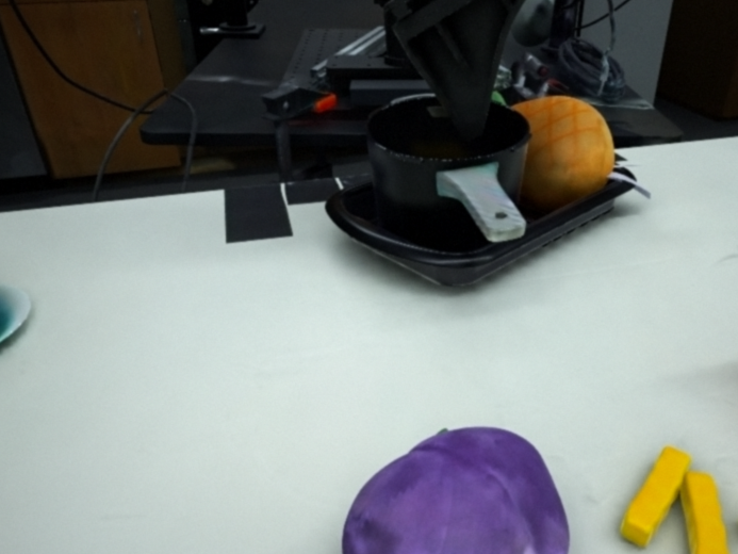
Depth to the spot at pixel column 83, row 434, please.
approximately 32.2 centimeters
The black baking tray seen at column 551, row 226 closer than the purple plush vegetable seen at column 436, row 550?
nope
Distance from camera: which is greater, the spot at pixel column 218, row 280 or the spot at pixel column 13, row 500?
the spot at pixel column 218, row 280
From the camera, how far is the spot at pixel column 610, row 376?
approximately 33.8 centimeters
